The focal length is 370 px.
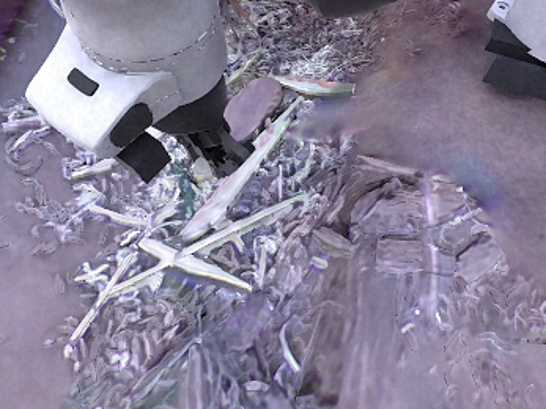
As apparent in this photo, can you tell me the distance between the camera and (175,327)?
0.434 meters

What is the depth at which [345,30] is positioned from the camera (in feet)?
2.082

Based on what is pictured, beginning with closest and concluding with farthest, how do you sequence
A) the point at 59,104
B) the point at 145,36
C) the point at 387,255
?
the point at 145,36
the point at 59,104
the point at 387,255

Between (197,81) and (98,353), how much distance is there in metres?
0.328

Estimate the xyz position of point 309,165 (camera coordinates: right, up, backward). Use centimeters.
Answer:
(5.0, 5.2, -49.5)

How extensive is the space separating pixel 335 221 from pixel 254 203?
0.380 ft

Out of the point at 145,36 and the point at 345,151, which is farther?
the point at 345,151

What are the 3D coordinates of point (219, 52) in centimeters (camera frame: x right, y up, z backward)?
(-3.5, 10.1, -24.9)

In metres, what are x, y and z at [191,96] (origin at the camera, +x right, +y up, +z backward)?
(-0.054, 0.073, -0.255)

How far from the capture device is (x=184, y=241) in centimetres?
47.1

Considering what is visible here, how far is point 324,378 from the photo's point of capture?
1.185 ft

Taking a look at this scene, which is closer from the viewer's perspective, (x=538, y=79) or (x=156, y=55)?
(x=156, y=55)

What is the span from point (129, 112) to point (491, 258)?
0.359 meters

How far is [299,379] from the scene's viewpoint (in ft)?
1.250

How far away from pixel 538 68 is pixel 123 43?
45.6 centimetres

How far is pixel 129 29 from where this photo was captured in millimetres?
199

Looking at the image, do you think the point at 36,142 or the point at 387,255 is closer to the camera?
the point at 387,255

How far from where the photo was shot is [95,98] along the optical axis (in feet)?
0.751

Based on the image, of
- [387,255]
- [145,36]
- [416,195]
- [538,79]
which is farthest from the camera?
[538,79]

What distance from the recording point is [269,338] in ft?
1.385

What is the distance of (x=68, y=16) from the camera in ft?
0.690

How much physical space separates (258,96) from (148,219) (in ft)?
0.773

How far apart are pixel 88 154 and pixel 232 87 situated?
0.229 m
